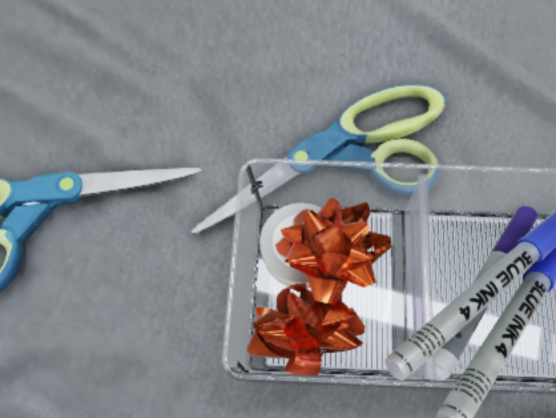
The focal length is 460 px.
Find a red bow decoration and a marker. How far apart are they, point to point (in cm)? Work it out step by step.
Red bow decoration: at (286, 332), depth ≈ 25.0 cm
Marker: at (472, 298), depth ≈ 24.7 cm
Gap across the image ≈ 10.3 cm
Depth gap = 25.0 - 24.7 = 0.3 cm
Straight-line distance = √(gap across the image² + depth gap²) = √(10.3² + 0.3²) = 10.3 cm
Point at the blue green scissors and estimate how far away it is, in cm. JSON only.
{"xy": [49, 192], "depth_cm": 31.5}
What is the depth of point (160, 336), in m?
0.30
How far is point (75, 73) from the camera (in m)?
0.36
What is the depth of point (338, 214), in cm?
27.4
